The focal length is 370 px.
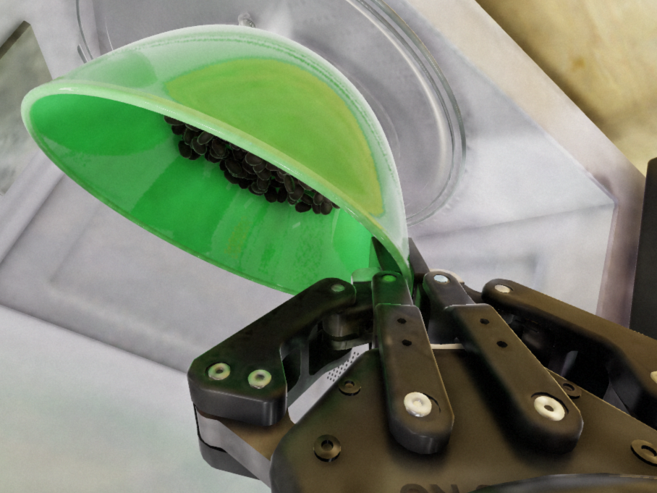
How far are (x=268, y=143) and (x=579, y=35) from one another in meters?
0.206

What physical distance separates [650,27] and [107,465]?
30.4 cm

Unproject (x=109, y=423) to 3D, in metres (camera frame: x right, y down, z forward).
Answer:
(-0.098, 0.079, 0.165)

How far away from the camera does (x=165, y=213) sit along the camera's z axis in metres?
0.211

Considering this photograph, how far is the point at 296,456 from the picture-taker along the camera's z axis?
2.74 inches

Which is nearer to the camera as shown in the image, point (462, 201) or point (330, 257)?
point (330, 257)

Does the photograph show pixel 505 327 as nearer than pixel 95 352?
Yes

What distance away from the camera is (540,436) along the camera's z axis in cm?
7.1

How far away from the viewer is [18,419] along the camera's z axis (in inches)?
5.21

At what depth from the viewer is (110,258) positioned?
35.9 centimetres

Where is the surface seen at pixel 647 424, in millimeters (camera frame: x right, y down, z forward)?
(72, 40, 86)

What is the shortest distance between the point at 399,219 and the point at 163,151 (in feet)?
0.461

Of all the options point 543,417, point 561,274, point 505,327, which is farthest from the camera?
point 561,274

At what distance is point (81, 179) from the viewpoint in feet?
0.554

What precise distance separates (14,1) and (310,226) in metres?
0.179

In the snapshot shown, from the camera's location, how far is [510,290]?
12.2 centimetres

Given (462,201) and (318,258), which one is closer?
(318,258)

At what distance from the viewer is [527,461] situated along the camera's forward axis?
0.231 ft

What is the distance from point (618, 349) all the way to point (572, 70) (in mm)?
191

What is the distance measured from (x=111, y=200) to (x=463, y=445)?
189mm

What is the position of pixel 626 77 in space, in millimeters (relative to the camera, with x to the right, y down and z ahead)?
(168, -95, 212)

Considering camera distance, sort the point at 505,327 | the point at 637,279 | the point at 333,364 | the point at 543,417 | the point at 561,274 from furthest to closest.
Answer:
the point at 561,274
the point at 637,279
the point at 333,364
the point at 505,327
the point at 543,417

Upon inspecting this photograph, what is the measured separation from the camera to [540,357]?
0.121 metres
